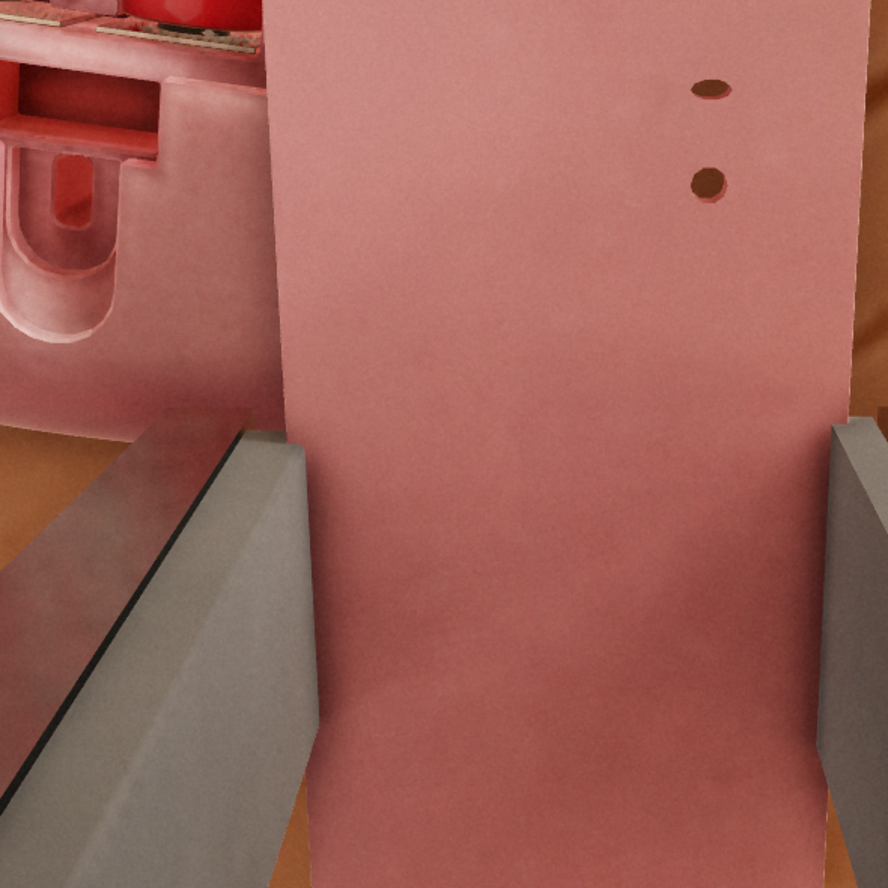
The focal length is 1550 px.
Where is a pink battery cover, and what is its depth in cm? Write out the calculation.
Location: (446, 345)
Endpoints: (310, 550), (825, 550)
Apparent size = 825 − 310 = 515 px
Real size ≈ 2.4 cm
Distance = focal length × real size ÷ apparent size = 1550 × 2.4 ÷ 515 = 7.2 cm
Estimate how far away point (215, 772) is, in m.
0.052
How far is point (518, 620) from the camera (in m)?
0.072
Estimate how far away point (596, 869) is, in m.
0.075
